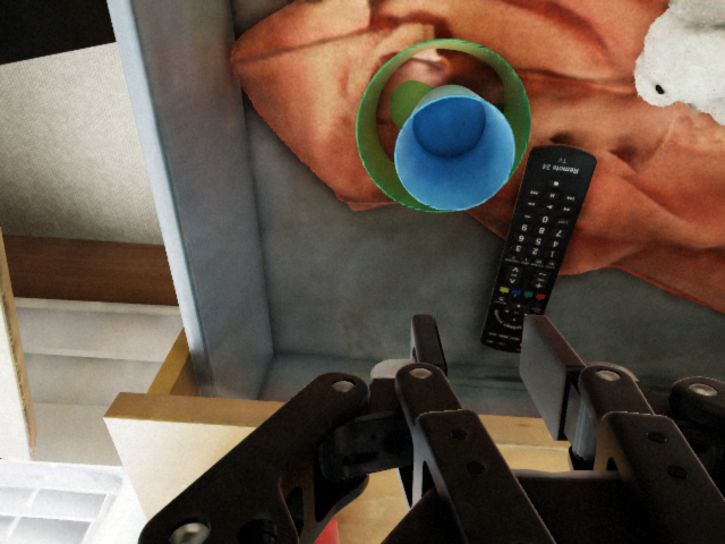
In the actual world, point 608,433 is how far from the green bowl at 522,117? They're about 305 mm apart.
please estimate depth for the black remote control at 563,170 It's roughly 391 mm from the lens.
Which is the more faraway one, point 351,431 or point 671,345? Point 671,345 is further away.
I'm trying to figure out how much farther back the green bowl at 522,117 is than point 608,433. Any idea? It's 263 mm farther away.
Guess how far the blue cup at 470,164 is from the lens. 384 mm or so.
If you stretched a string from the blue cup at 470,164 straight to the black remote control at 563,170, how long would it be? 73 mm or so.
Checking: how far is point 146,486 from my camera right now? Maybe 343 mm.
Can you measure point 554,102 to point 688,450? I'd say 347 mm.
